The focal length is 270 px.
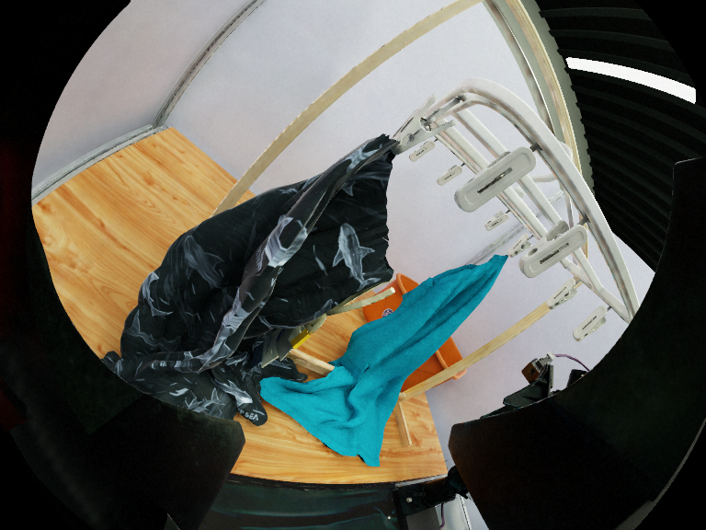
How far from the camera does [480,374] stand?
80.2cm

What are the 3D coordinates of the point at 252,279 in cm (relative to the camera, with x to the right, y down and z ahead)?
(-6.6, 0.9, 16.7)

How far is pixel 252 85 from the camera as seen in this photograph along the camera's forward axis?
22.43 inches

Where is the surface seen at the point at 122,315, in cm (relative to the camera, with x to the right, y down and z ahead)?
(-29.8, 6.5, 25.0)

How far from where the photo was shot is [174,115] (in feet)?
1.857

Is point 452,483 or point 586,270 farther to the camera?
point 452,483

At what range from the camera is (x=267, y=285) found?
175 mm

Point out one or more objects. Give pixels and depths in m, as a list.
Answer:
- teal blue cloth (360, 377): 0.486 m
- white hanger (504, 99): 0.116 m
- wooden rack (459, 8): 0.152 m
- dark patterned cloth (248, 270): 0.199 m

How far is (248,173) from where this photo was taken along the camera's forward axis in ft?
0.763

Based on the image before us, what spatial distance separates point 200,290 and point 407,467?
604 mm

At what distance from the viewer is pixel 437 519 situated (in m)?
0.395

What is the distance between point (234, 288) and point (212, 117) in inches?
25.59

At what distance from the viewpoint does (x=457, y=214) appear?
3.050 ft

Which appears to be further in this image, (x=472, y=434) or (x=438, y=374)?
(x=438, y=374)

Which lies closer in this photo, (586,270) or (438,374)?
(586,270)

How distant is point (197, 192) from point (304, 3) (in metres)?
0.566

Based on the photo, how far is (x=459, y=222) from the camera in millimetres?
952

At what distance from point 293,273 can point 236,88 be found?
25.62 inches
